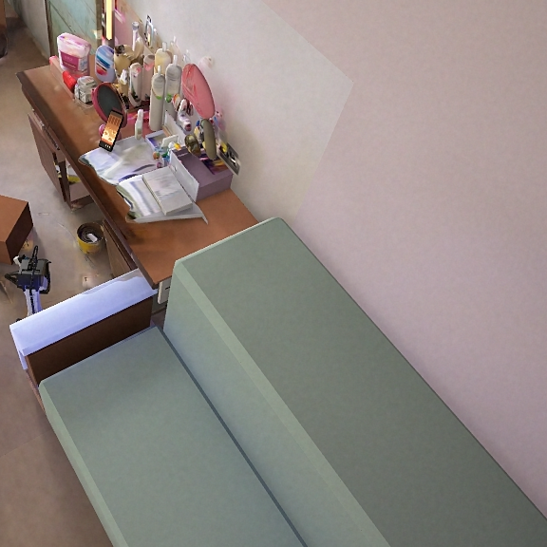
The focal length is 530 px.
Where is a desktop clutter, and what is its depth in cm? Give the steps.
Pixel: (210, 172)
Endpoints: (161, 124), (230, 186)
Size in pixels = √((230 − 161)² + (186 − 124)²) = 93 px
True size ≈ 40.2 cm
Depth = focal length × true size ÷ size in pixels = 530 × 40.2 ÷ 93 = 229.1 cm
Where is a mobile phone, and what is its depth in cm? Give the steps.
Pixel: (109, 138)
Endpoints: (105, 149), (118, 112)
Size in pixels = √((118 − 105)² + (149 − 112)²) = 39 px
True size ≈ 16.0 cm
Depth = focal length × true size ÷ size in pixels = 530 × 16.0 ÷ 39 = 217.4 cm
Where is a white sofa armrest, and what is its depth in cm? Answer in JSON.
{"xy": [134, 292], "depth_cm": 202.8}
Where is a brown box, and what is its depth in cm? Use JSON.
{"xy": [5, 234], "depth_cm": 248.9}
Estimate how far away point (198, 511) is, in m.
1.76
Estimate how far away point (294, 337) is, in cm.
170.2
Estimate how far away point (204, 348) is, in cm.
185.5
